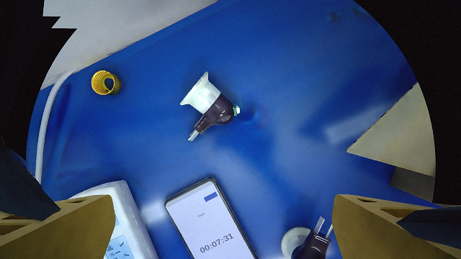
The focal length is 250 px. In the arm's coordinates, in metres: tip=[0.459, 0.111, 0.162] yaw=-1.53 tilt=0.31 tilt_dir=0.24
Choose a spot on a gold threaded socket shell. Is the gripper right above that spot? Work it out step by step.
Gold threaded socket shell: pixel (97, 87)
Spot straight below the gripper: (239, 145)
Gap right in the image: about -0.177 m
Gap up in the image: about 0.073 m
Image right, in the arm's axes = (cos(yaw), sin(yaw)) = (cos(-1.53), sin(-1.53)) = (0.041, -0.999)
Image up, in the arm's axes = (-sin(yaw), cos(yaw)) = (0.999, 0.041)
Move = gap right * image right + gap up * image up = -0.177 * (0.041, -0.999) + 0.073 * (0.999, 0.041) = (0.066, 0.180) m
New position = tip + move = (0.459, 0.111) + (0.066, 0.180) = (0.525, 0.291) m
Distance to move = sqrt(0.066^2 + 0.180^2) = 0.192 m
Lined up (within 0.02 m)? 0.192 >= 0.02, so no
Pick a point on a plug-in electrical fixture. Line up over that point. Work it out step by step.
Plug-in electrical fixture: pixel (210, 108)
Spot straight below the gripper: (239, 145)
Gap right in the image: about -0.030 m
Gap up in the image: about 0.045 m
Image right, in the arm's axes = (cos(yaw), sin(yaw)) = (cos(-1.53), sin(-1.53)) = (0.041, -0.999)
Image up, in the arm's axes = (-sin(yaw), cos(yaw)) = (0.999, 0.041)
Move = gap right * image right + gap up * image up = -0.030 * (0.041, -0.999) + 0.045 * (0.999, 0.041) = (0.044, 0.032) m
New position = tip + move = (0.459, 0.111) + (0.044, 0.032) = (0.503, 0.143) m
Distance to move = sqrt(0.044^2 + 0.032^2) = 0.054 m
Lined up before moving (within 0.02 m)? 0.054 >= 0.02, so no
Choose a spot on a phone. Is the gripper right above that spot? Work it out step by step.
Phone: pixel (201, 219)
Spot straight below the gripper: (239, 145)
Gap right in the image: about -0.047 m
Gap up in the image: about -0.093 m
Image right, in the arm's axes = (cos(yaw), sin(yaw)) = (cos(-1.53), sin(-1.53)) = (0.041, -0.999)
Image up, in the arm's axes = (-sin(yaw), cos(yaw)) = (0.999, 0.041)
Move = gap right * image right + gap up * image up = -0.047 * (0.041, -0.999) + (-0.093) * (0.999, 0.041) = (-0.095, 0.043) m
New position = tip + move = (0.459, 0.111) + (-0.095, 0.043) = (0.364, 0.154) m
Distance to move = sqrt((-0.095)^2 + 0.043^2) = 0.104 m
Lined up (within 0.02 m)? 0.104 >= 0.02, so no
